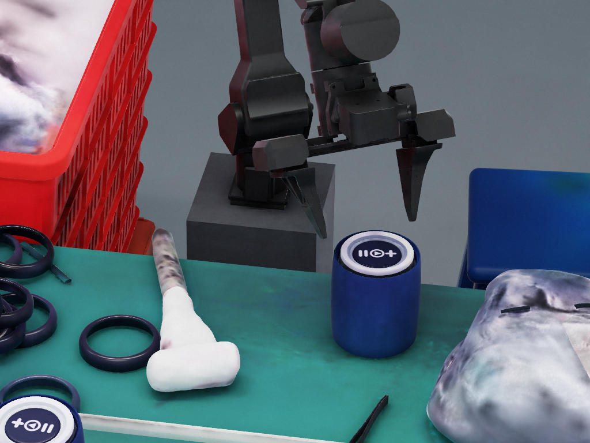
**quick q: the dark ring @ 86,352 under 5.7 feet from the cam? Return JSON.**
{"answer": false}

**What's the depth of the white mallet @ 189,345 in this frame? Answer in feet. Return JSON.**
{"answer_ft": 7.3}

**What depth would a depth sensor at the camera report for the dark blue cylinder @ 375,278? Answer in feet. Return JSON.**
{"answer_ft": 7.3}

